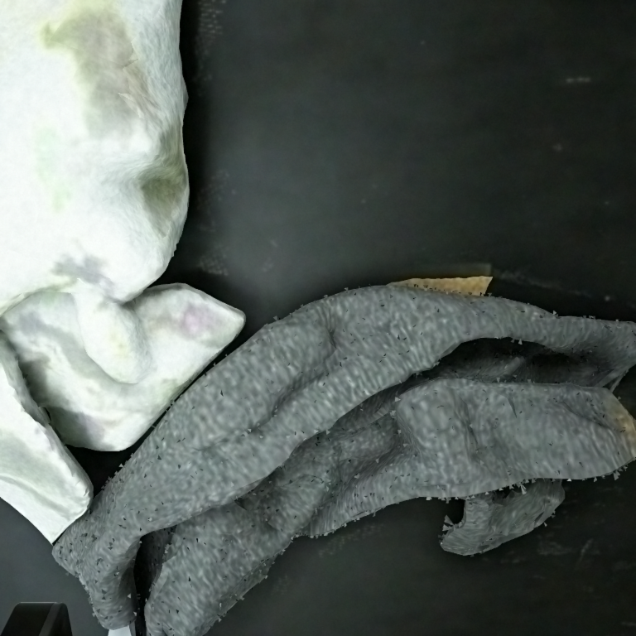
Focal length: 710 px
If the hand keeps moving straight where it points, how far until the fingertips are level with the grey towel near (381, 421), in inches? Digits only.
5.3
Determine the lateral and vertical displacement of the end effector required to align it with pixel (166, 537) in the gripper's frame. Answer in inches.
2.6 left and 3.8 down
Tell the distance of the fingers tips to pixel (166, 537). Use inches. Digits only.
6.7
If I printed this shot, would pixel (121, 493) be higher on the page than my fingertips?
yes
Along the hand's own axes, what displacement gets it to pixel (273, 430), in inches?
0.9 left, 1.6 down and 4.5 forward
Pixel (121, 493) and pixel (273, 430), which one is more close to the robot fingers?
pixel (273, 430)
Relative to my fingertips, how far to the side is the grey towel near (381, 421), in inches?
0.7 right
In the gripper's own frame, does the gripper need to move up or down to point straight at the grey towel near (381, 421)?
down
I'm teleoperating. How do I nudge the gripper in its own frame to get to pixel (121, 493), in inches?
2.9 left, 2.5 down and 4.3 forward
